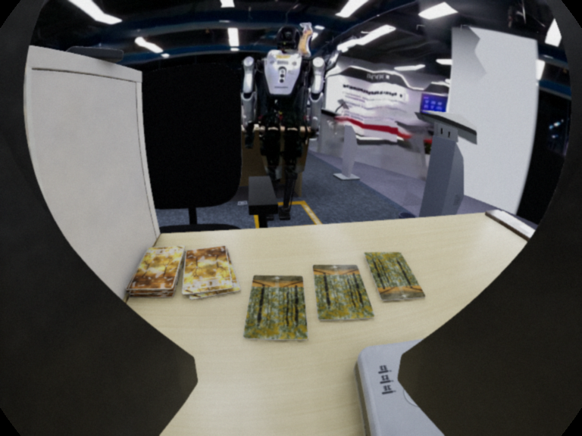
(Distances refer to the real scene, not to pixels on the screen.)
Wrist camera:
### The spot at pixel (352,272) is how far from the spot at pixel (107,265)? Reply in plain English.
The real-world distance between the spot at pixel (107,265) and the spot at pixel (352,272) is approximately 258 mm.

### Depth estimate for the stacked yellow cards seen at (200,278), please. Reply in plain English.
Measured from the camera, the stacked yellow cards seen at (200,278) are 239 mm away.

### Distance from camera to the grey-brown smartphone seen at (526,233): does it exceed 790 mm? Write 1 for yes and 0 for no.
0

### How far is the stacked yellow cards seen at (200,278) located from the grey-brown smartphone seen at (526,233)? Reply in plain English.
Straight-line distance, the stacked yellow cards seen at (200,278) to the grey-brown smartphone seen at (526,233): 595 mm.

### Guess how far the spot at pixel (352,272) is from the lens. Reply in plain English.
Seen from the camera, the spot at pixel (352,272) lies at a depth of 259 mm.

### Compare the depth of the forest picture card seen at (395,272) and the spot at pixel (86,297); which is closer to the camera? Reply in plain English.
When the forest picture card seen at (395,272) and the spot at pixel (86,297) are compared by distance to the camera, the closer is the spot at pixel (86,297).

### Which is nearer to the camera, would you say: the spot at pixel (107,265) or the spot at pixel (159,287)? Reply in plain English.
Comparing the spot at pixel (107,265) and the spot at pixel (159,287), the smaller distance from the camera belongs to the spot at pixel (107,265).

